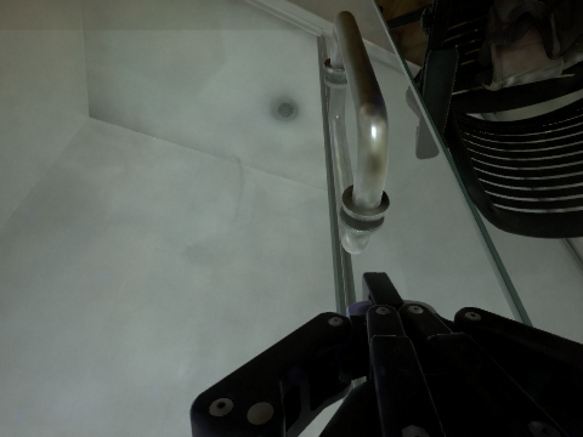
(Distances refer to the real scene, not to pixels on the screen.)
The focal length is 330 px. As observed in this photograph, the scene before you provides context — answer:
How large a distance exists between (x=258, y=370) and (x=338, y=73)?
12.54 inches

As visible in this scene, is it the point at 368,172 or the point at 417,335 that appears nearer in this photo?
the point at 417,335

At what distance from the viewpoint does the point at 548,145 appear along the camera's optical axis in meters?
0.697

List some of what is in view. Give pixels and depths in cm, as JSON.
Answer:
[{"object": "towel", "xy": [518, 34], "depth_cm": 63.1}]

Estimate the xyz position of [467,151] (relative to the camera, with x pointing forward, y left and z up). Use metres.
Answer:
(0.655, -0.372, 0.141)

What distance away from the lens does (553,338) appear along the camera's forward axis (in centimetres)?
9.5

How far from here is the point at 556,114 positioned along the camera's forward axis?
2.478 ft

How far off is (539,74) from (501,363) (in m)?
0.796

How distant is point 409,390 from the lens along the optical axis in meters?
0.074

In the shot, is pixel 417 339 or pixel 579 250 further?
pixel 579 250

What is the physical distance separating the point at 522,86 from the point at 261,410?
105.7 cm

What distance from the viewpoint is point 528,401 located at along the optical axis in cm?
6.8

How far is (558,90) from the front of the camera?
807mm

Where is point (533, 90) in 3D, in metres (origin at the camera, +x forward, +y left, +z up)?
(0.821, -0.652, 0.342)

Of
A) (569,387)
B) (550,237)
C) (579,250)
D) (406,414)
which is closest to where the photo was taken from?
(406,414)

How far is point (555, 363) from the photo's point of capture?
8.9 centimetres

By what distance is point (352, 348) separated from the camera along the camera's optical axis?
0.110 meters

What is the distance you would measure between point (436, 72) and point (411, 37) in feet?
2.509
